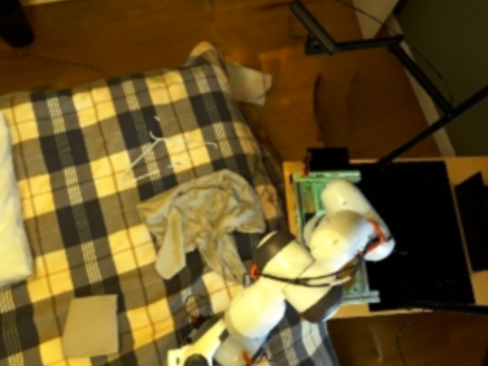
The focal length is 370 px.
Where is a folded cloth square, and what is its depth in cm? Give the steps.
Position in the image: (82, 317)
Edge pixels: (88, 296), (90, 356)
Size in pixels = sqrt((90 - 88)^2 + (356 - 296)^2) = 60 px
True size: about 20.2 cm
Depth = focal length * true size / size in pixels = 370 * 20.2 / 60 = 124.6 cm
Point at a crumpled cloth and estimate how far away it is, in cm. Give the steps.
Position in the image: (174, 217)
Edge pixels: (159, 250), (263, 217)
Size in pixels = sqrt((263 - 159)^2 + (250 - 217)^2) = 109 px
True size: about 42.8 cm
Depth = focal length * true size / size in pixels = 370 * 42.8 / 109 = 145.3 cm
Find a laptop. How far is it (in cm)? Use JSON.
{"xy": [487, 231], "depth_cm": 128.6}
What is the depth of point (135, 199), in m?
1.469
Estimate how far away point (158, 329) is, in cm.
135.8
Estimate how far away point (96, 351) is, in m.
1.281
